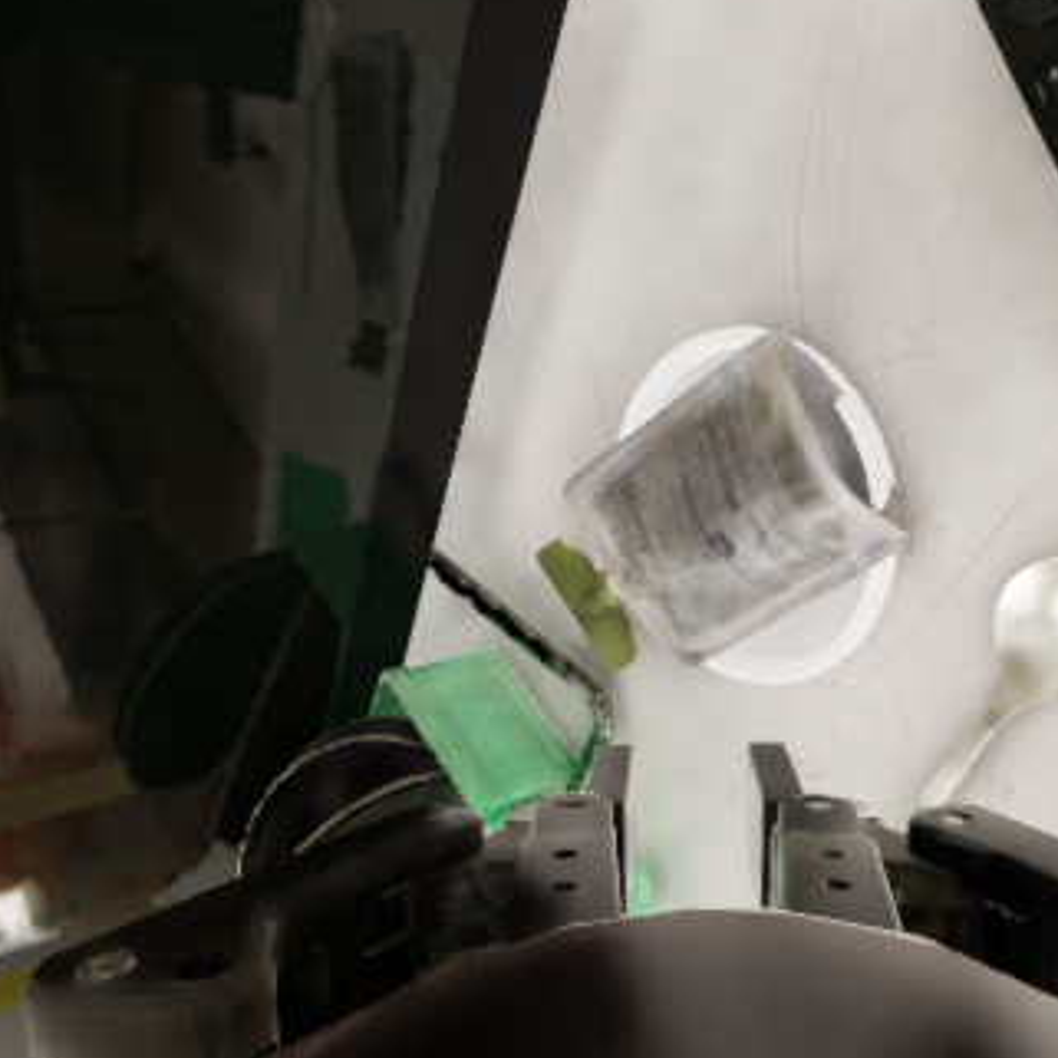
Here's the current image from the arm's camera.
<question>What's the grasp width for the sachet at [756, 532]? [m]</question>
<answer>0.075 m</answer>
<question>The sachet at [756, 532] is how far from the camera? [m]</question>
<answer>0.277 m</answer>
